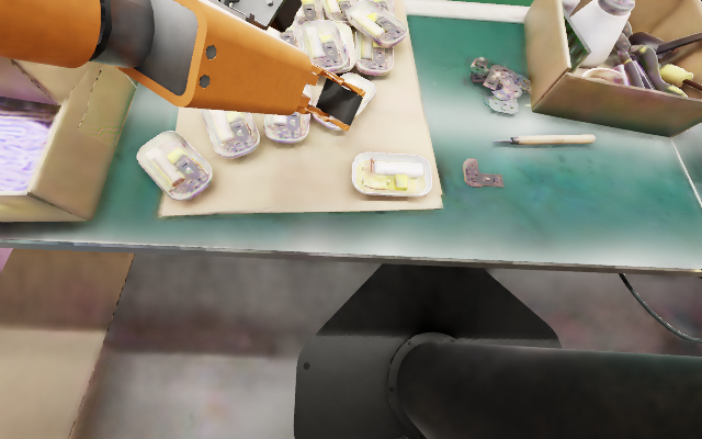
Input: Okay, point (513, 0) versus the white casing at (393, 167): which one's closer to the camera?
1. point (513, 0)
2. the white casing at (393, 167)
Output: 2
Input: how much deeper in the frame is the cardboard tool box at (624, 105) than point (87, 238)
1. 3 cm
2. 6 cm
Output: 2
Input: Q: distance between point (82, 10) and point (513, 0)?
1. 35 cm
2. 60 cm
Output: 2
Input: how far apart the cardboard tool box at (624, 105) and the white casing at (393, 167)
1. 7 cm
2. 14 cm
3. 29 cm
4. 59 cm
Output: 3
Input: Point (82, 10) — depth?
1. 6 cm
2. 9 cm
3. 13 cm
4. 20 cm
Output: 2
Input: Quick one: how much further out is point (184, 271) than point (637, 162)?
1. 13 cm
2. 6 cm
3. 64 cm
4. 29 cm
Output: 3
